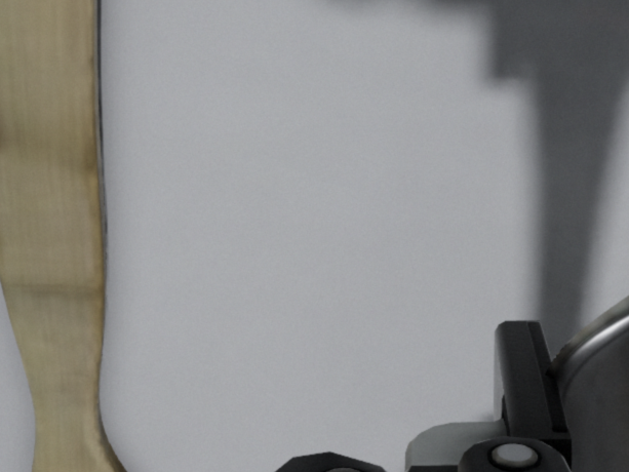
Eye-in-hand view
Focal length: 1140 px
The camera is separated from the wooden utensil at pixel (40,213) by 9.1 in.
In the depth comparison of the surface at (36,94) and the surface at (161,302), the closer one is the surface at (36,94).
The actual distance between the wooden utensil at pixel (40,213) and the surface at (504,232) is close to 3.8 in.
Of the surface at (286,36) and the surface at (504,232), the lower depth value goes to the surface at (286,36).
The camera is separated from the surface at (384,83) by 8.6 in.
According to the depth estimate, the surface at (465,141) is 9.0 in from the camera.
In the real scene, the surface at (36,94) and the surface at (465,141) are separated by 3.3 in, point to point.
